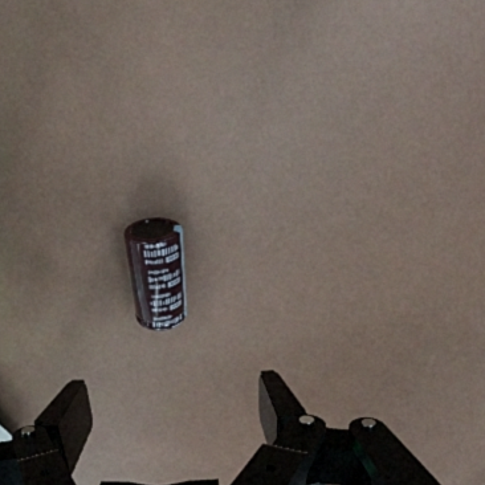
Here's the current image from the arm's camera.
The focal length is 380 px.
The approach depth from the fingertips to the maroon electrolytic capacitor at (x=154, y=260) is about 4.9 cm.
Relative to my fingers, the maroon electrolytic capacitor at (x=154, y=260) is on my left.
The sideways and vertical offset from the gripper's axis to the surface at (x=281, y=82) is 5.6 cm right and 14.8 cm up.
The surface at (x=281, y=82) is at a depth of 17.8 cm.
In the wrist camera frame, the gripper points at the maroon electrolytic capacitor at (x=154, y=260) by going up.
